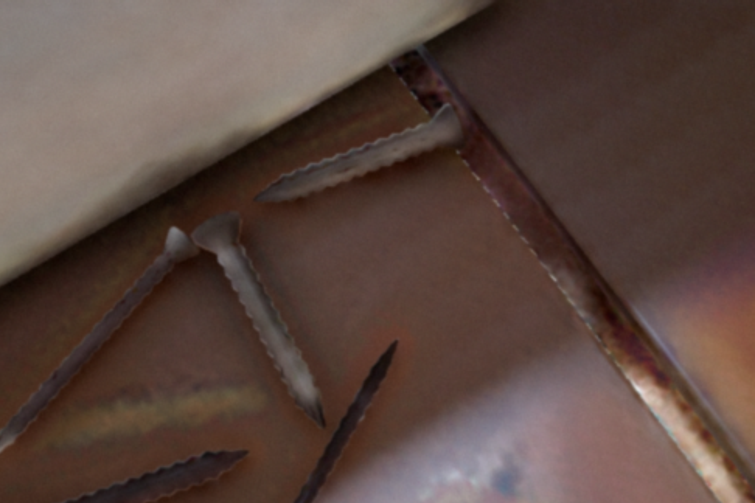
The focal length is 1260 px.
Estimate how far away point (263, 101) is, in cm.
14.9
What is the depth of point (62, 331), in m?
0.151
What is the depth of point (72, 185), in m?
0.140
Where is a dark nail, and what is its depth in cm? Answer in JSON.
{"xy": [334, 444], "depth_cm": 14.4}
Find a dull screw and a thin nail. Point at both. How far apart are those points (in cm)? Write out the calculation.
Dull screw: pixel (423, 134), depth: about 15.4 cm
Thin nail: pixel (176, 247), depth: about 15.0 cm
Difference in the image plane: about 3.3 cm
Depth difference = 15.4 - 15.0 = 0.4 cm
Straight-line distance = sqrt(difference in the image plane^2 + depth difference^2) = sqrt(3.3^2 + 0.4^2) = 3.3 cm
